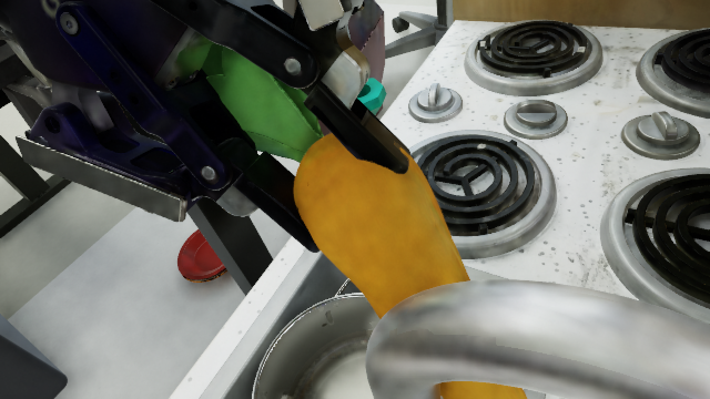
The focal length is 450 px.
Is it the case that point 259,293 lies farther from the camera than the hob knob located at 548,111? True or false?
False
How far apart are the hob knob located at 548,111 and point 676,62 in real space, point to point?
13.1 cm
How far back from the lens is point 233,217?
77.8 cm
